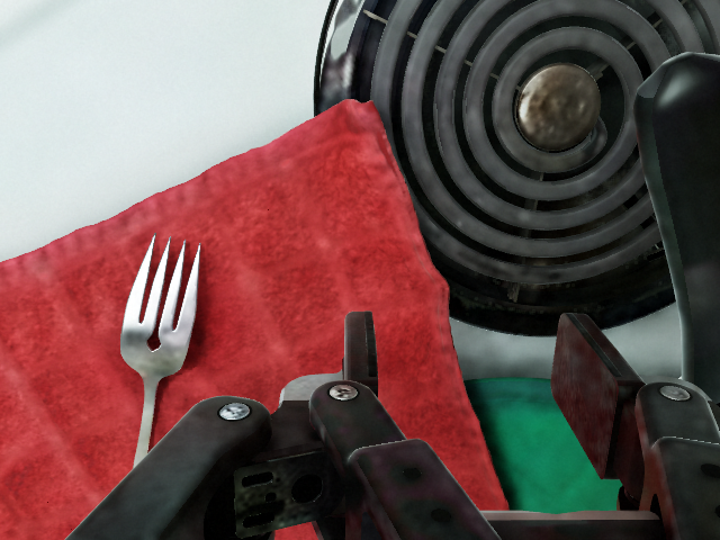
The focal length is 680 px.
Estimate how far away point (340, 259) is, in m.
0.270
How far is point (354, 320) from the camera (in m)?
0.155
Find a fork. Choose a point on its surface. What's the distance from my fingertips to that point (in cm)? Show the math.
Where the fingertips would meet: at (460, 346), depth: about 16.9 cm
Fork: at (165, 354), depth: about 26.6 cm
Forward = object depth - fingertip depth = 26.6 - 16.9 = 9.7 cm
Right of the fingertips: about -10.0 cm
Down from the fingertips: about 1.4 cm
Straight-line distance = sqrt(forward^2 + right^2 + down^2) = sqrt(9.7^2 + (-10.0)^2 + 1.4^2) = 14.0 cm
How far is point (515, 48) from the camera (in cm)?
27.7
